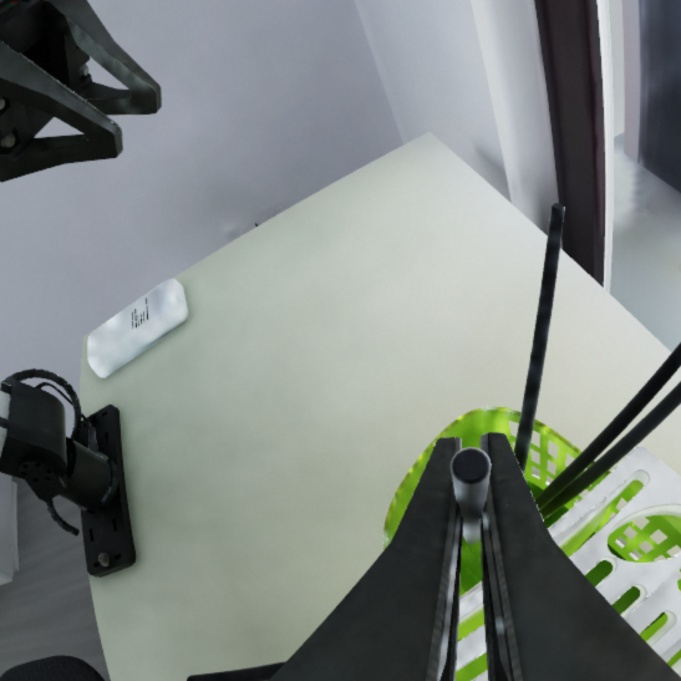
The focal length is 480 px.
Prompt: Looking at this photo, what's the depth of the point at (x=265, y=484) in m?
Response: about 0.422 meters

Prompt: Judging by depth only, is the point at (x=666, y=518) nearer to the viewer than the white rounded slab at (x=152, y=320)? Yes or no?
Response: yes

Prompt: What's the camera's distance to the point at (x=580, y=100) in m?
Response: about 0.524 meters

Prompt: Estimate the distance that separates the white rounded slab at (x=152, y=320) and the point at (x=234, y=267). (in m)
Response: about 0.128 meters

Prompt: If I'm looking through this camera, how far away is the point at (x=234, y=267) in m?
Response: about 0.608 meters

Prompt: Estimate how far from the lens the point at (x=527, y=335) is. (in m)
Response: about 0.393 meters

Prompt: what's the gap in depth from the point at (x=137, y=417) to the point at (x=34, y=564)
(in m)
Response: about 0.895 meters

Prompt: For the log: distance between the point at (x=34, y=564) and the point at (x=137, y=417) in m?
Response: about 1.506 meters

